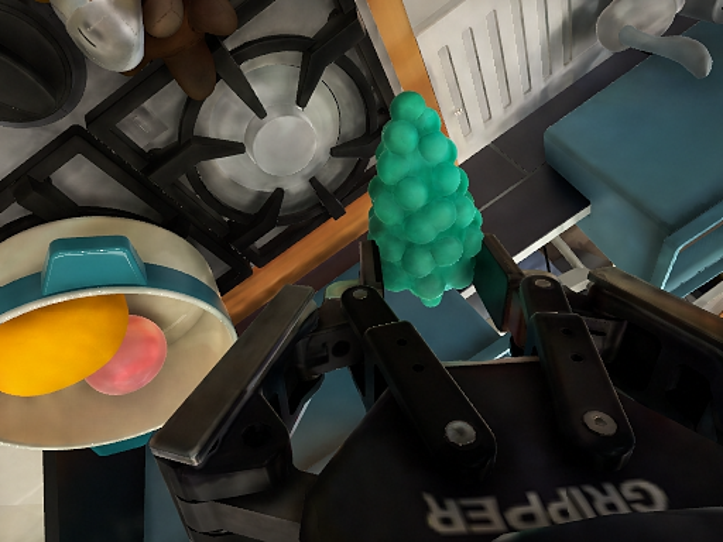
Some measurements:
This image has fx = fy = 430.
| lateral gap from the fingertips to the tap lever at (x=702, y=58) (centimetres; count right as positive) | +16 |
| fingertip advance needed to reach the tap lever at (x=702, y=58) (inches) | 3 |
